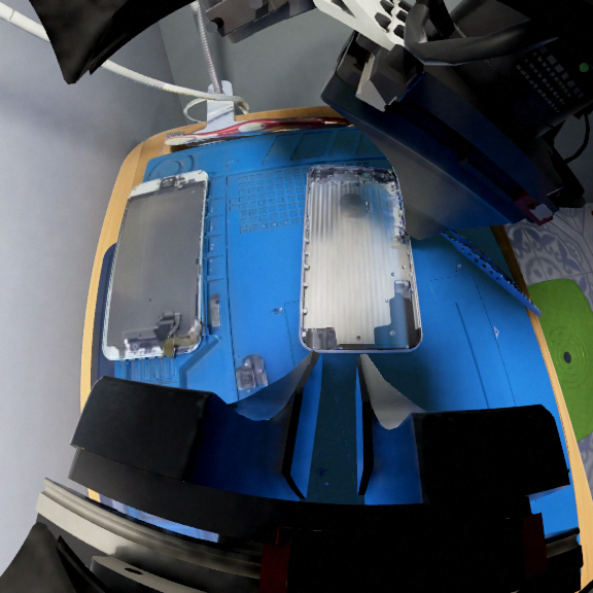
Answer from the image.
If the jaws kept going straight ahead, would they pass within 0.036 metres of pixel column 451, row 301?
(A) Yes
(B) No
(B) No
how much further forward from the jaw tips to the phone screen assembly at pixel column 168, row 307
(A) 0.049 metres
(B) 0.074 metres
(C) 0.022 metres
(D) 0.033 metres
(D) 0.033 metres
How far is it, along the gripper's heading, from the fingertips to the silver phone housing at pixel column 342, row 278?
(A) 0.073 metres
(B) 0.103 metres
(A) 0.073 metres
How far sideways must you move the gripper to be aligned with the phone screen assembly?
(A) left 0.109 metres
(B) right 0.109 metres
(A) left 0.109 metres
In which lateral direction, left or right, does pixel column 272, row 351 sit relative to the gripper?
(A) right
(B) left
(B) left
is the gripper right of pixel column 515, row 314
(A) Yes
(B) No
(B) No
